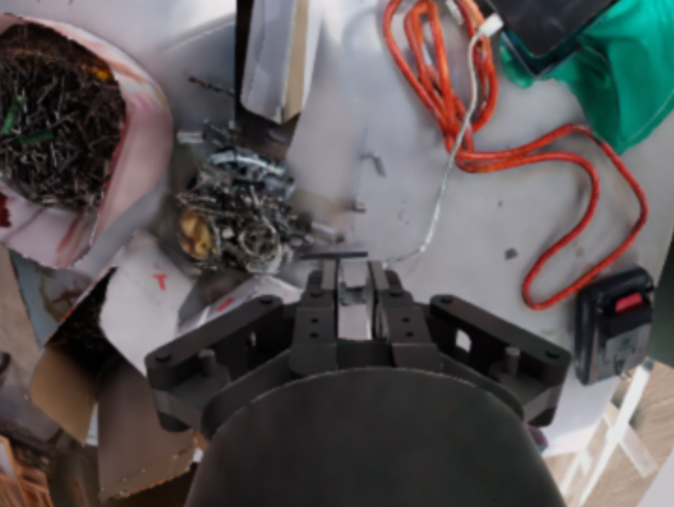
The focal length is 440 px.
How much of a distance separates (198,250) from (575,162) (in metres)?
0.285

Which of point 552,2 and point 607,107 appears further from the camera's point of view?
point 607,107

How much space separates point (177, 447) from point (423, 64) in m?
0.290

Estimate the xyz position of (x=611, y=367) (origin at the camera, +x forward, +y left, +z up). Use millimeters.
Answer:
(347, -257, -108)

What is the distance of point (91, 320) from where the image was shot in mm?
314

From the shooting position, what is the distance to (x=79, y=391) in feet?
0.996

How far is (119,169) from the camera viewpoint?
9.42 inches

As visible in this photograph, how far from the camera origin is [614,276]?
0.331 metres

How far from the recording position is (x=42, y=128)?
26.0 centimetres

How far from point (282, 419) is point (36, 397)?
1.060 feet

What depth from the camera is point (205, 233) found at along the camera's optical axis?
0.303 meters

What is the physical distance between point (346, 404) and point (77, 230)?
29.4 centimetres

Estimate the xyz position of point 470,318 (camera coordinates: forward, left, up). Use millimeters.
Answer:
(143, -45, -22)

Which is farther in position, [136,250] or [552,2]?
[136,250]

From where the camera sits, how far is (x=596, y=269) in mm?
320

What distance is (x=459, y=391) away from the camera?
7.0 centimetres
